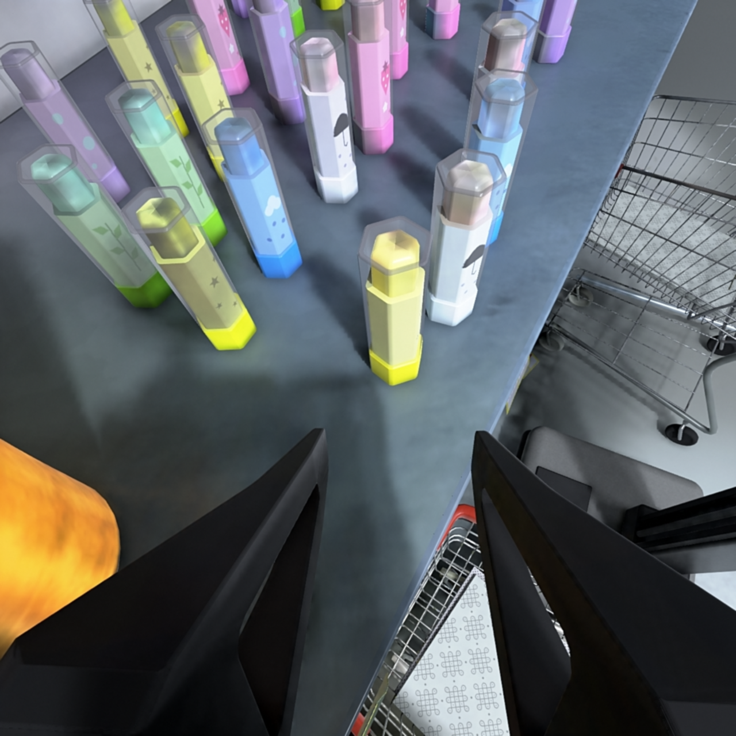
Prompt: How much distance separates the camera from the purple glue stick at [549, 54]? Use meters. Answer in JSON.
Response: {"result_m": 0.286}

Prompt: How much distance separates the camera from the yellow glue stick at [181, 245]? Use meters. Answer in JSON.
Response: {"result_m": 0.144}

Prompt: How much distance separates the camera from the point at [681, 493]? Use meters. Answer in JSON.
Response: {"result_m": 1.165}

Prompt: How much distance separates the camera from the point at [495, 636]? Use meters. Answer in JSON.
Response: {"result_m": 0.093}

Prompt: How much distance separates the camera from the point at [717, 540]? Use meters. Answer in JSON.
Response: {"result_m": 0.780}

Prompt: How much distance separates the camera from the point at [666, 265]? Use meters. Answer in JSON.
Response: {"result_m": 1.144}

